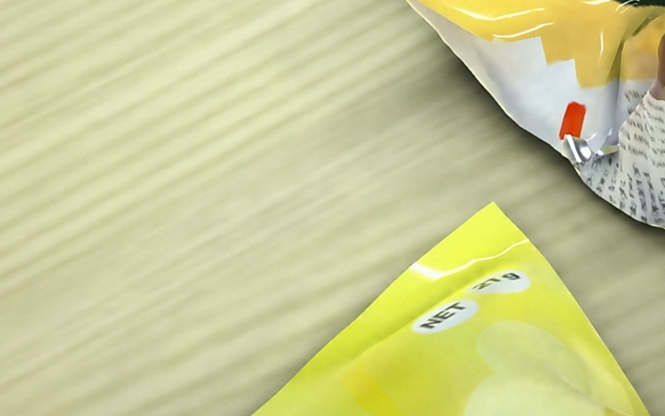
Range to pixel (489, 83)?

The depth is 0.627 metres.

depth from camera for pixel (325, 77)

Close to 0.646 metres.

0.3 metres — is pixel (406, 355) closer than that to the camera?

No

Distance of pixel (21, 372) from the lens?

About 0.610 metres.

